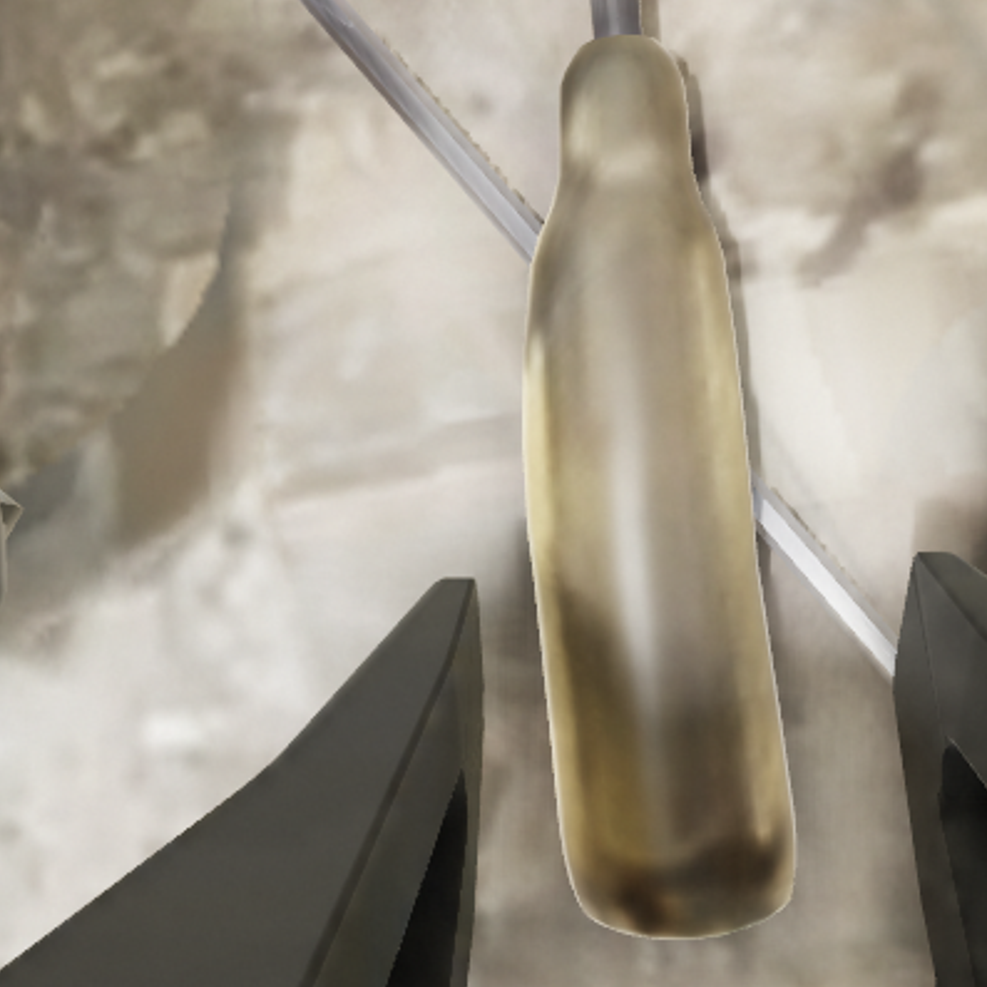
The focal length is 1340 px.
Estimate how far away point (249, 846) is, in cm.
6.2
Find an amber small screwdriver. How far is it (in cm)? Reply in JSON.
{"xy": [650, 423], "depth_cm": 10.7}
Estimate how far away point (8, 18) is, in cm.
13.5
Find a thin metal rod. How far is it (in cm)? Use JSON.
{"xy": [346, 21], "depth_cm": 12.5}
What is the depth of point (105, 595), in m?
0.14
